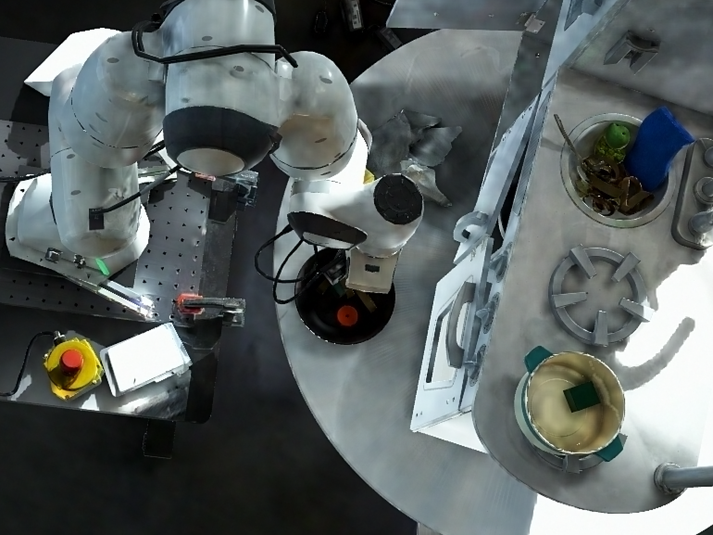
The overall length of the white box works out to 0.13 m.
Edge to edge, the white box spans 0.08 m.
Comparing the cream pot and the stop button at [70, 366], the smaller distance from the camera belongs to the cream pot.
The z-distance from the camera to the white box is 1.66 m.
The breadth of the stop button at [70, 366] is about 0.08 m.
